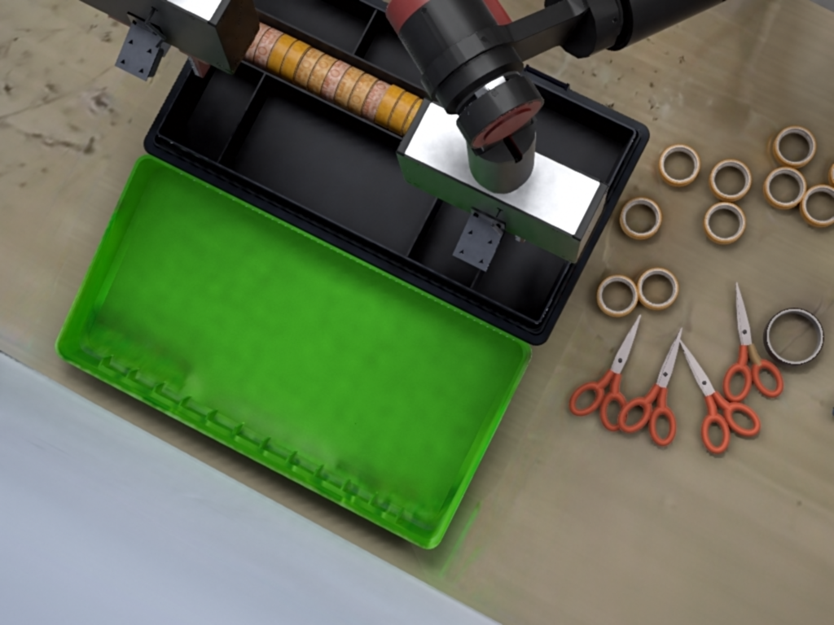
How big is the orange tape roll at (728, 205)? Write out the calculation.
Physical size ~ 3.5 cm
Endpoints: (703, 223), (745, 223)
Size in pixels = 745 - 703 = 42 px
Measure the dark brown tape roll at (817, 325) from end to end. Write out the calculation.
Physical size ~ 5.0 cm
Endpoints: (766, 350), (820, 323)
Size in pixels = sqrt((820 - 766)**2 + (350 - 323)**2) = 60 px
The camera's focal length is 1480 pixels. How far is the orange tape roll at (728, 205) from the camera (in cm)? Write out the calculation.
Distance from the camera = focal length * physical size / size in pixels = 1480 * 3.5 / 42 = 123.3 cm
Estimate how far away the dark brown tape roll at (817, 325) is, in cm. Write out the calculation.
Distance from the camera = focal length * physical size / size in pixels = 1480 * 5.0 / 60 = 123.3 cm
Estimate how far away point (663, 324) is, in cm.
126.4
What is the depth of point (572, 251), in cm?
103.3
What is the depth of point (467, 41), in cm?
84.3
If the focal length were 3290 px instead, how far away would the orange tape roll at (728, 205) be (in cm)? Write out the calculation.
Distance from the camera = focal length * physical size / size in pixels = 3290 * 3.5 / 42 = 274.2 cm
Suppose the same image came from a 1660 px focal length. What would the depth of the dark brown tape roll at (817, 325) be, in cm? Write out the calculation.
Distance from the camera = focal length * physical size / size in pixels = 1660 * 5.0 / 60 = 138.3 cm
